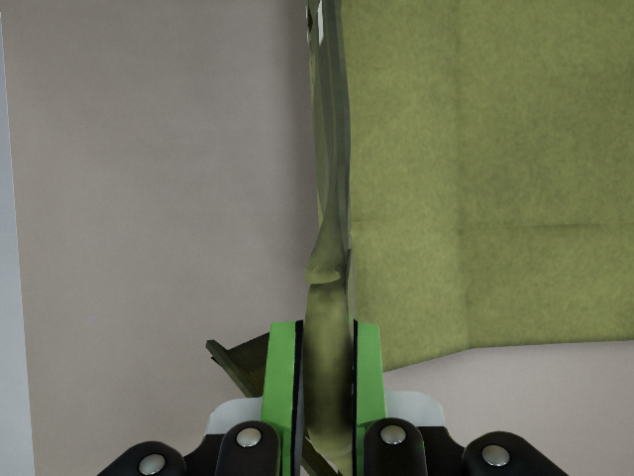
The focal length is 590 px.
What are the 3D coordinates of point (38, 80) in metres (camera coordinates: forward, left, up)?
(0.334, 0.158, 0.089)

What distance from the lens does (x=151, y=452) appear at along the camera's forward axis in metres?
0.117

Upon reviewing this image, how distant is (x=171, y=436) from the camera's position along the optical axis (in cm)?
35.1

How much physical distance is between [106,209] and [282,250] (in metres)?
0.104

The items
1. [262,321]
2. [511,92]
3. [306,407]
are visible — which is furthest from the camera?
[262,321]

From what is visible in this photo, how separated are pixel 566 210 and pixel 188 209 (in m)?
0.215

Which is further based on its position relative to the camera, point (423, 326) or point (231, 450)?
point (423, 326)

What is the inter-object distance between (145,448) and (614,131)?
309mm

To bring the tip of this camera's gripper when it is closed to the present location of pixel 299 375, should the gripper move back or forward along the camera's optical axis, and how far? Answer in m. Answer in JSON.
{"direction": "back", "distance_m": 0.025}

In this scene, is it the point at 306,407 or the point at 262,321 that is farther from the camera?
the point at 262,321

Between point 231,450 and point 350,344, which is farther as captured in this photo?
point 350,344

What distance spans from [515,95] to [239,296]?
0.193 m

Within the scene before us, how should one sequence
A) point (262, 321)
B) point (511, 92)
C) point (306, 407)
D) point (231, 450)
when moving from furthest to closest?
1. point (262, 321)
2. point (511, 92)
3. point (306, 407)
4. point (231, 450)

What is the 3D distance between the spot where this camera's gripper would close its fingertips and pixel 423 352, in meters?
0.185

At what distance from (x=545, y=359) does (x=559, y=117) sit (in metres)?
0.144

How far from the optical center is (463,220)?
1.091 feet

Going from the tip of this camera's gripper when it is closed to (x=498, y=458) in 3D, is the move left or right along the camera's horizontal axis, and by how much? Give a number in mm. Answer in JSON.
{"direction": "right", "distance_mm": 30}

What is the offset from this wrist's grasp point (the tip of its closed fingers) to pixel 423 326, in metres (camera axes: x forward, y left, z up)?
(0.171, -0.057, -0.018)

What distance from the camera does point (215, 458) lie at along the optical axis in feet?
0.398

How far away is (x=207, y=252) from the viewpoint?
34.5 cm

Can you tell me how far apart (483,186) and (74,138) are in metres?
0.233

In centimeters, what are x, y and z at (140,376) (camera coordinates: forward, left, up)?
(34.8, 10.4, -8.1)

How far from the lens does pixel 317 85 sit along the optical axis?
216 mm

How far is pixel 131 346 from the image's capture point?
0.346m

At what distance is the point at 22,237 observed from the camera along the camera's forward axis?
33.9 cm

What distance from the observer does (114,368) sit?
1.138 feet

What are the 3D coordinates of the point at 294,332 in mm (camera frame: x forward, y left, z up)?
(153, 6, -24)
